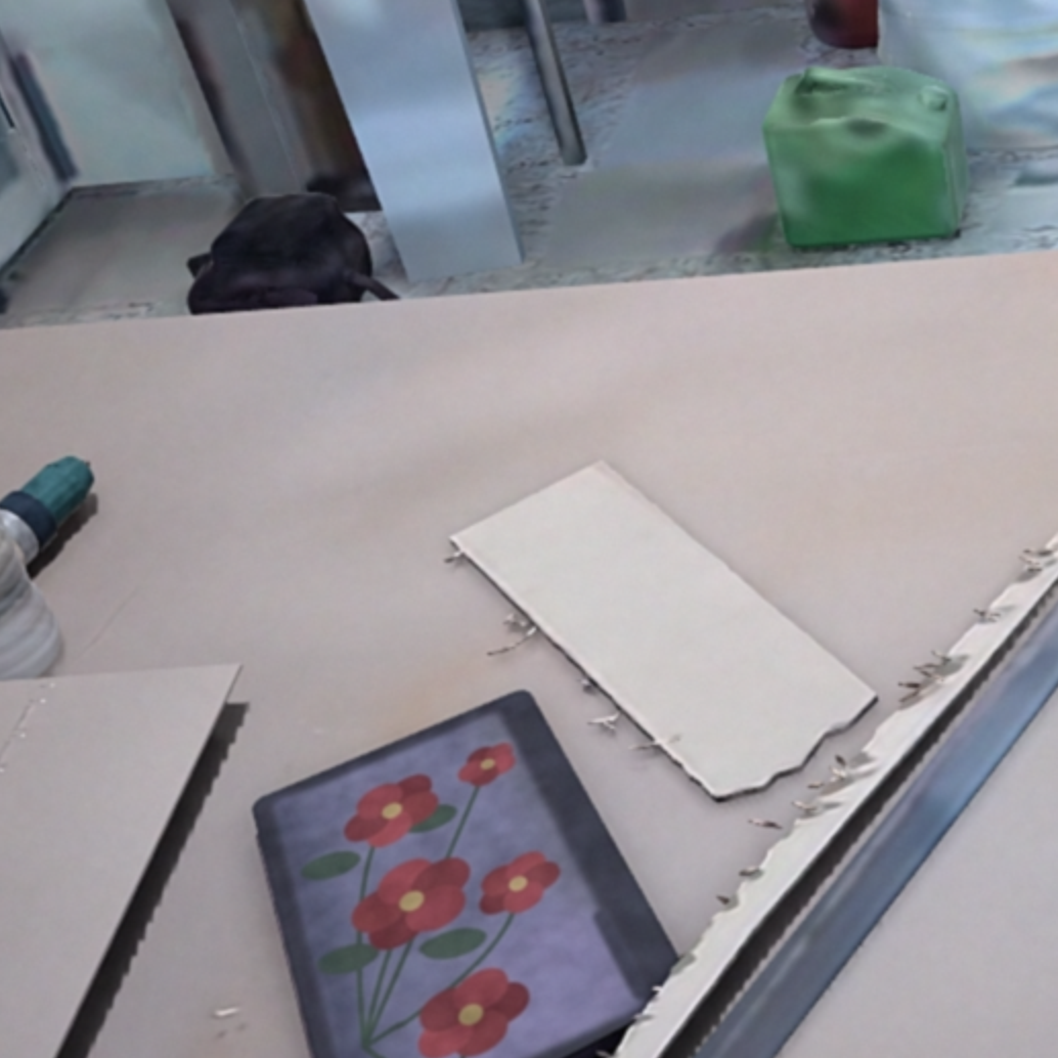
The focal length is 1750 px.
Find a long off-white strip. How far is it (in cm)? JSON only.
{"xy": [662, 1020], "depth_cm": 75.9}
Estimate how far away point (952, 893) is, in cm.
80.2
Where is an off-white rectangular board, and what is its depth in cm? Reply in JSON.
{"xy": [633, 559], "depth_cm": 105.2}
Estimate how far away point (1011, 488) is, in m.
1.03
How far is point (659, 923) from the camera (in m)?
0.81
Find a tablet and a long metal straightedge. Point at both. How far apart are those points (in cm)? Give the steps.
Tablet: at (512, 889), depth ≈ 84.7 cm
Long metal straightedge: at (809, 968), depth ≈ 78.4 cm
Offset across the image ≈ 13.8 cm
Depth offset = 84.7 - 78.4 = 6.3 cm
Distance = √(offset across the image² + depth offset²) = √(13.8² + 6.3²) = 15.2 cm
